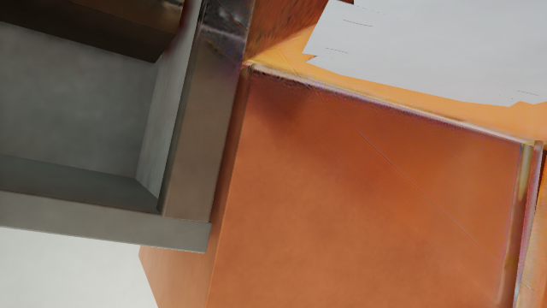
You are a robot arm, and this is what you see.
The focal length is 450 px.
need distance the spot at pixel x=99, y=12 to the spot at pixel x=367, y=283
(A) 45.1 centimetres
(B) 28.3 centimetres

A

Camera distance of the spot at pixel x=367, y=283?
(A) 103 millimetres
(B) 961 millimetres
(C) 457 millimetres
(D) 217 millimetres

C

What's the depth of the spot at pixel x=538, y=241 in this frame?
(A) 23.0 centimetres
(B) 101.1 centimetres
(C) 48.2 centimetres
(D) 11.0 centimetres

C

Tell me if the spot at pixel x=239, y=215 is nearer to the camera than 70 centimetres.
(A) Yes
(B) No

A

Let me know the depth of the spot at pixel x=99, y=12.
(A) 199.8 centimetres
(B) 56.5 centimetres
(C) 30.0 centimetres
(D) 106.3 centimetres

B

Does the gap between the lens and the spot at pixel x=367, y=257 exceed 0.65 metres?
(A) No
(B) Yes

A

